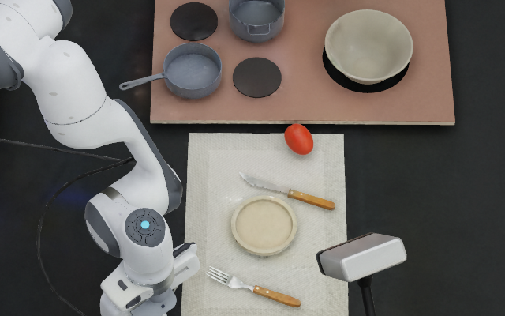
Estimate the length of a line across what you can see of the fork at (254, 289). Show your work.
Physical size ≈ 18.7 cm
Edge pixels: (207, 272), (299, 306)
Size in pixels = √((299 − 207)² + (306 − 272)²) = 98 px
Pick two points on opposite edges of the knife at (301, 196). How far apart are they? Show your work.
Physical size ≈ 19.5 cm
Edge pixels: (242, 177), (335, 207)
Size in pixels = √((335 − 242)² + (207 − 177)²) = 98 px
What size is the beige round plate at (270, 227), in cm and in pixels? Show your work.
Physical size ≈ 12.7 cm
Edge pixels: (233, 235), (294, 215)
Size in pixels = √((294 − 233)² + (235 − 215)²) = 64 px
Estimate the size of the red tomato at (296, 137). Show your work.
Physical size ≈ 6.6 cm
Edge pixels: (287, 128), (311, 151)
Size in pixels = √((311 − 287)² + (151 − 128)²) = 33 px
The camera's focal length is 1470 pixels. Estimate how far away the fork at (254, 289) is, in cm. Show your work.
Depth = focal length × physical size / size in pixels = 1470 × 18.7 / 98 = 280.5 cm
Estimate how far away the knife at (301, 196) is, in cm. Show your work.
Depth = focal length × physical size / size in pixels = 1470 × 19.5 / 98 = 292.5 cm
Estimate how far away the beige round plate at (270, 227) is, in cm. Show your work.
Depth = focal length × physical size / size in pixels = 1470 × 12.7 / 64 = 291.7 cm
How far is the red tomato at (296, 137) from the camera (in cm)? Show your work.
Depth = focal length × physical size / size in pixels = 1470 × 6.6 / 33 = 294.0 cm
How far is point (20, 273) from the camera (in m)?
2.80
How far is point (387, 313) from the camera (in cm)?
276.5
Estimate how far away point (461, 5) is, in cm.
315.9
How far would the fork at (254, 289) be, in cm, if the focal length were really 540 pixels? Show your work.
Depth = focal length × physical size / size in pixels = 540 × 18.7 / 98 = 103.0 cm
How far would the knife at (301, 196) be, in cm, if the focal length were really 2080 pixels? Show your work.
Depth = focal length × physical size / size in pixels = 2080 × 19.5 / 98 = 413.9 cm
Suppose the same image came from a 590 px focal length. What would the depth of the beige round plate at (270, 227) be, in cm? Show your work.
Depth = focal length × physical size / size in pixels = 590 × 12.7 / 64 = 117.1 cm
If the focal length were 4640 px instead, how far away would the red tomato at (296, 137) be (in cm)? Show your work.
Depth = focal length × physical size / size in pixels = 4640 × 6.6 / 33 = 928.0 cm
